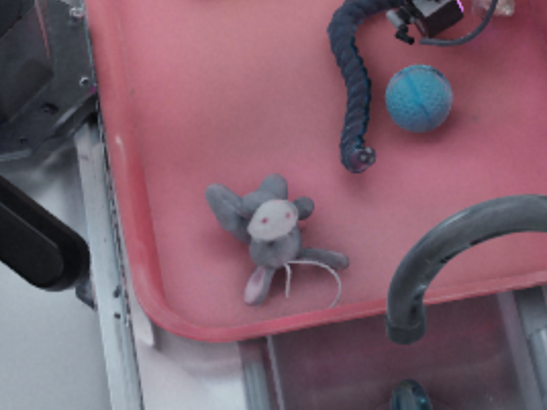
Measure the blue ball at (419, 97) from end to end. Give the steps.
Actual size ≈ 4.0 cm
Opposite edges: (419, 65), (419, 132)
Size in the image = 132 − 65 = 67 px
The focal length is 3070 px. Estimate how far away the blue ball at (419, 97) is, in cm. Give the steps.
Distance from the camera = focal length × actual size ÷ size in the image = 3070 × 4.0 ÷ 67 = 183.3 cm
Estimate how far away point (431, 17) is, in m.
1.914
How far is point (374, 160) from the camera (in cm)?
183.6
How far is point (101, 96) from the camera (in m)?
1.909
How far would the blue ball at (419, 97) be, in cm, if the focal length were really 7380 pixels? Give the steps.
Distance from the camera = focal length × actual size ÷ size in the image = 7380 × 4.0 ÷ 67 = 440.6 cm
